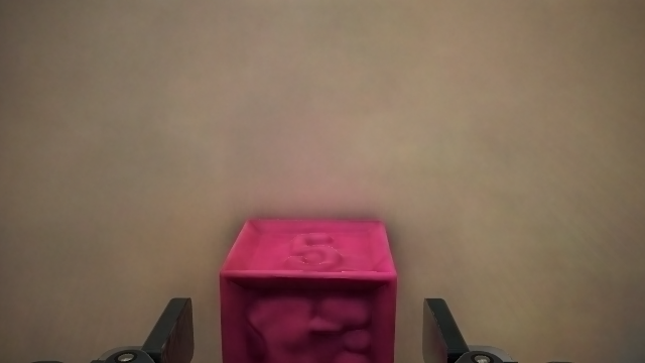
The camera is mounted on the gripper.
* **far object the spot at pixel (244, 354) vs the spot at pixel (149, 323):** the spot at pixel (149, 323)
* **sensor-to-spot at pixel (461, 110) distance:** 215 millimetres
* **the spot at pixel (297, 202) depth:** 224 millimetres
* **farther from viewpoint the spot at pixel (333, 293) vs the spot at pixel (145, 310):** the spot at pixel (145, 310)
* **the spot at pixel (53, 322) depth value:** 236 millimetres
